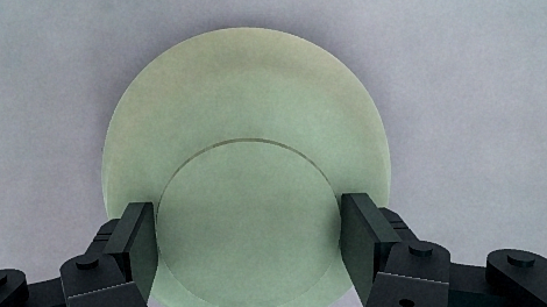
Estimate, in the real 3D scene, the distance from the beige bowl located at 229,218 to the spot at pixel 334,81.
around 5.8 centimeters
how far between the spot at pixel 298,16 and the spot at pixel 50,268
around 16.1 centimeters
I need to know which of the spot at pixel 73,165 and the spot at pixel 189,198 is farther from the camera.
the spot at pixel 73,165
